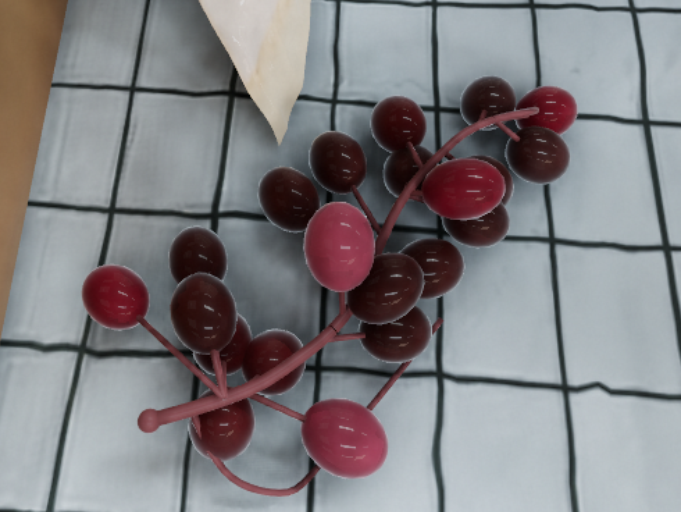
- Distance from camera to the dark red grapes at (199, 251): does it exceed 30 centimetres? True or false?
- False
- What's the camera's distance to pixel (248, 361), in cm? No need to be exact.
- 15 centimetres
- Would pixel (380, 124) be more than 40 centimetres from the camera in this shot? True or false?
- False
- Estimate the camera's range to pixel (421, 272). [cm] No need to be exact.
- 15 centimetres
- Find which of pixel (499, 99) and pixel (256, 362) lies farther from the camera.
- Pixel (499, 99)
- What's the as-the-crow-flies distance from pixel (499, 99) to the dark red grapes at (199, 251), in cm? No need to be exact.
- 11 centimetres
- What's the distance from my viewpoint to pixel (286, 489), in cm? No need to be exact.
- 16 centimetres
